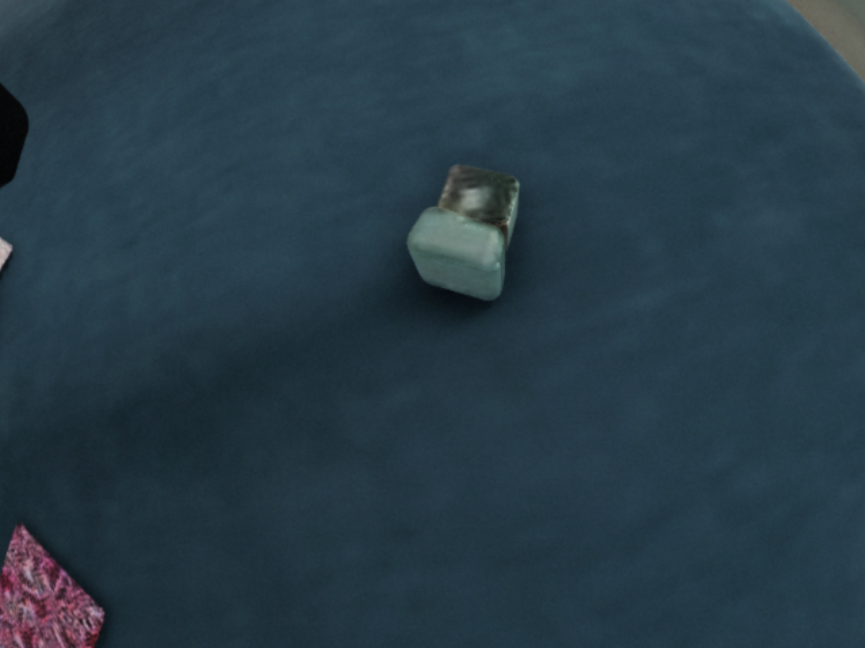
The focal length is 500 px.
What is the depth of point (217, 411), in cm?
14.7
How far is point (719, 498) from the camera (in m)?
0.12
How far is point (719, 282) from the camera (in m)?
0.14
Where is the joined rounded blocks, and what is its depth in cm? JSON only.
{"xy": [464, 227], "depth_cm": 13.1}
